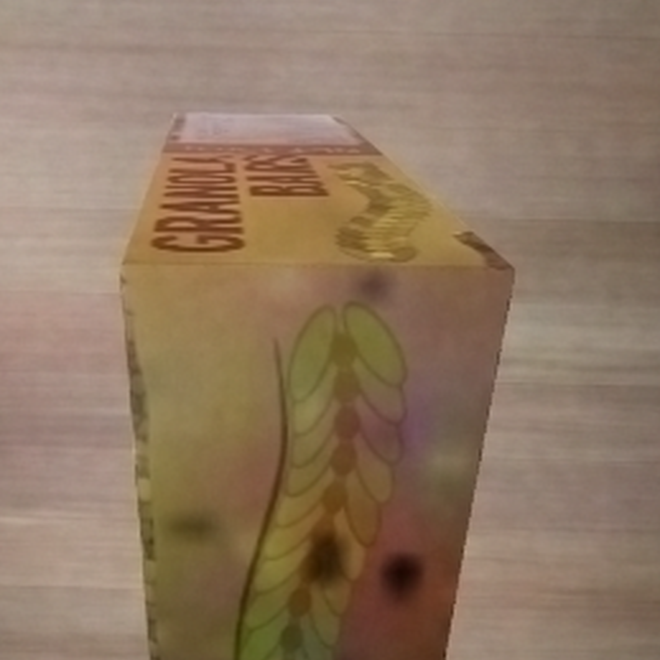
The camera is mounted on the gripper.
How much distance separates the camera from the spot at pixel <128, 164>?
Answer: 14.0 inches
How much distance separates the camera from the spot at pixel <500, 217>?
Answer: 14.8 inches
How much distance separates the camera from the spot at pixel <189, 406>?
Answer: 3.3 inches
